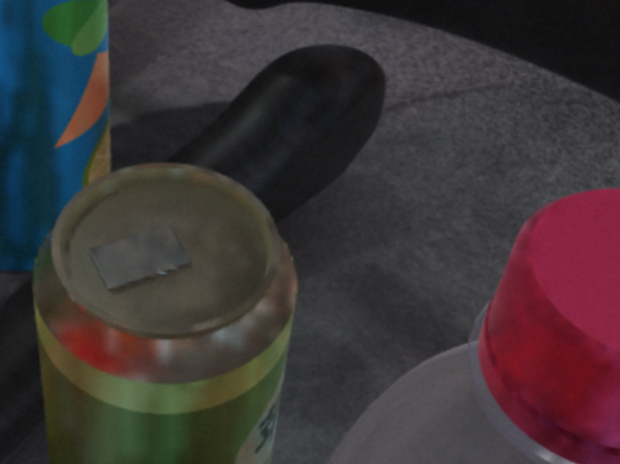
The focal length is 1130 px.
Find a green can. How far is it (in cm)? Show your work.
Pixel: (175, 308)
Edges: (41, 369), (283, 369)
Size in the image = 283 − 41 = 242 px
Physical size ≈ 6.1 cm
Depth = focal length × physical size / size in the image = 1130 × 6.1 / 242 = 28.5 cm
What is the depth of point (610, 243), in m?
0.135
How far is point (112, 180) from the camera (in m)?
0.293
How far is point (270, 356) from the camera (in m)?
0.274
